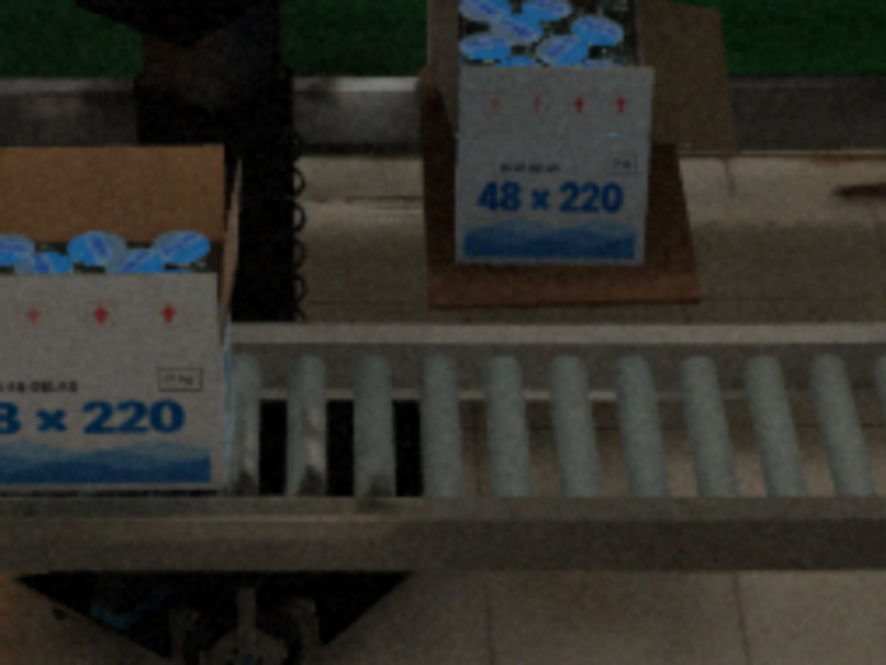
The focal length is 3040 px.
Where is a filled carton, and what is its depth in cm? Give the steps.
Pixel: (103, 320)
Edge pixels: (66, 147), (66, 489)
Apparent size = 489 − 147 = 342 px
Physical size ≈ 36.6 cm
Depth = focal length × physical size / apparent size = 3040 × 36.6 / 342 = 325.3 cm
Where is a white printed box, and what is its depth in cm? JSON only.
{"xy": [555, 96], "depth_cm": 335.0}
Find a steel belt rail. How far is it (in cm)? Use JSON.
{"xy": [807, 113], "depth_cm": 386.3}
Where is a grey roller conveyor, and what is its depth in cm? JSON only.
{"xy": [159, 516], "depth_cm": 311.5}
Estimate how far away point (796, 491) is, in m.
3.175
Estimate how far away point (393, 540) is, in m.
3.128
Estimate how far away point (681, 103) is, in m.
3.462
